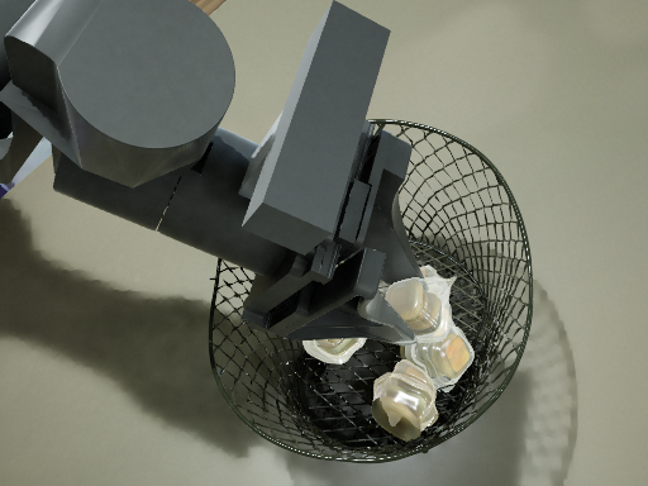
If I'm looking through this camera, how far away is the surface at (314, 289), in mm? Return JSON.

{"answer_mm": 317}

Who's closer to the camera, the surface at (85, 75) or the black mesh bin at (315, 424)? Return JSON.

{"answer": "surface at (85, 75)"}

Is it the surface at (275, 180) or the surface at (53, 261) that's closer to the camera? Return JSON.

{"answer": "surface at (275, 180)"}

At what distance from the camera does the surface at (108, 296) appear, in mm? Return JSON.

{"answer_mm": 520}

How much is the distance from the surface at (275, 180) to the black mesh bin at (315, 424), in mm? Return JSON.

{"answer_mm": 252}

